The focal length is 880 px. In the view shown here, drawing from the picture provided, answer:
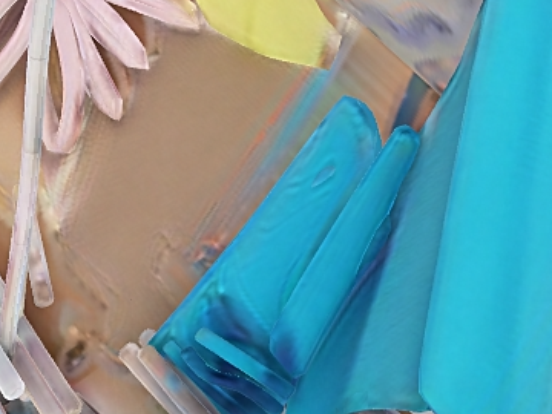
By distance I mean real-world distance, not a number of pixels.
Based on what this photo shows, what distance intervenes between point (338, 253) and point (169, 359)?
0.067m

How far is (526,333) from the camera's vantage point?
0.220m

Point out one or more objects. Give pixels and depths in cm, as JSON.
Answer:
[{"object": "long thin whitish rod", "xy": [37, 77], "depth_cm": 24.9}, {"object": "clear glue stick", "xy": [135, 368], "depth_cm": 29.6}, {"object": "folded blue paper", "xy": [410, 296], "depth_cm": 25.5}]

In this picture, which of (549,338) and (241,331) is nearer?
(549,338)

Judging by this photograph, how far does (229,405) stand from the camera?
284 mm

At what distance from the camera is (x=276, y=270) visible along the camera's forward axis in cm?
29.7

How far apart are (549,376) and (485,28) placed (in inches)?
3.79

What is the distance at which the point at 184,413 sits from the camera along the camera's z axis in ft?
0.943

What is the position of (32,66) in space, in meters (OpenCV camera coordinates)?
(-0.067, -0.039, 0.247)

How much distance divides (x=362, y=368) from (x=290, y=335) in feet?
0.081

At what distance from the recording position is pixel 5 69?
382mm

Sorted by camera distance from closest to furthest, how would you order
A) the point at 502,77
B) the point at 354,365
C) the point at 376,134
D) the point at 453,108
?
the point at 502,77
the point at 354,365
the point at 453,108
the point at 376,134

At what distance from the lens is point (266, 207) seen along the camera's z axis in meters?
0.320

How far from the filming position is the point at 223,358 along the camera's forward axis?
10.94 inches

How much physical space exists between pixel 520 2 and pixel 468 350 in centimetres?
10.1

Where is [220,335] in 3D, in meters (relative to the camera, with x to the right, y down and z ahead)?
(-0.018, 0.042, 0.293)

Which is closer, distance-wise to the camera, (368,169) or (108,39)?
(368,169)

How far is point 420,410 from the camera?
0.739ft
